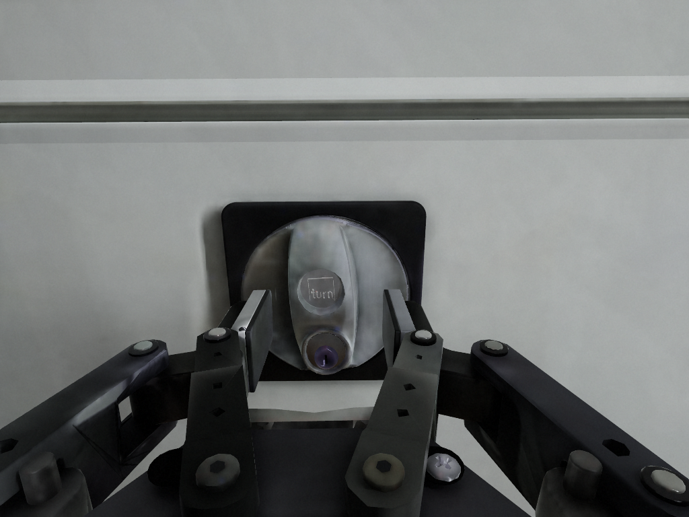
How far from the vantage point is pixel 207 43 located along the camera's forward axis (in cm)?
15.7

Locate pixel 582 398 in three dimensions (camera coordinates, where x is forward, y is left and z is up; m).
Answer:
(0.208, -0.120, -0.071)

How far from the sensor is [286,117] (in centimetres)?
18.7

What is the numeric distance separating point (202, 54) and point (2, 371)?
0.588 feet

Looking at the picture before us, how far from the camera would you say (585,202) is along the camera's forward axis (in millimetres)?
177

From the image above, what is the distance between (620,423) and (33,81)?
1.013 feet

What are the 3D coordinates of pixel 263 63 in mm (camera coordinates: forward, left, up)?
(159, 31, 75)

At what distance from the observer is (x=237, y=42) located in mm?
157

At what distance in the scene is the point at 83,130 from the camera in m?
0.17

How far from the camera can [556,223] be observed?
179mm

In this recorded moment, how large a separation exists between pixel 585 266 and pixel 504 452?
4.60 inches

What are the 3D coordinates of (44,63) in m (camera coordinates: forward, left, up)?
(0.158, 0.115, 0.075)

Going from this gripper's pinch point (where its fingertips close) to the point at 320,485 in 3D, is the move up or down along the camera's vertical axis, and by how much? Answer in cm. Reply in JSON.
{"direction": "down", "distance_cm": 1.9}

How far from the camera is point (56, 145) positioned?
0.17m

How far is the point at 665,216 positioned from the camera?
179 millimetres

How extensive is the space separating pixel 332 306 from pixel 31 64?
15.0cm

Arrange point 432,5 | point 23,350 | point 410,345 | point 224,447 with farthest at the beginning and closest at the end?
1. point 23,350
2. point 432,5
3. point 410,345
4. point 224,447

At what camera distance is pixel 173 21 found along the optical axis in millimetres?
154

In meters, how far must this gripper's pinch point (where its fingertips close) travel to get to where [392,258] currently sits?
0.04

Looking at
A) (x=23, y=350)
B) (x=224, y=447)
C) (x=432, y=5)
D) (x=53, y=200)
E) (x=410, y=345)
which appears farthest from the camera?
(x=23, y=350)

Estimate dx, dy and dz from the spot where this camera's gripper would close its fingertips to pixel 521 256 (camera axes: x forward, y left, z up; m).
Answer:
(0.018, -0.086, 0.022)

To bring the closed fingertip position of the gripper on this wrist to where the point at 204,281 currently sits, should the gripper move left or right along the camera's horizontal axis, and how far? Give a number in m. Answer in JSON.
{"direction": "left", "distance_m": 0.057}

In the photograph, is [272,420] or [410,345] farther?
[410,345]

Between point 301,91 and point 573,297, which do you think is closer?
point 301,91

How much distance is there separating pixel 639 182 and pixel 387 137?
4.26 inches

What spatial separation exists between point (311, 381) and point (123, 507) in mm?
137

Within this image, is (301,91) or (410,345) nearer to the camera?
(410,345)
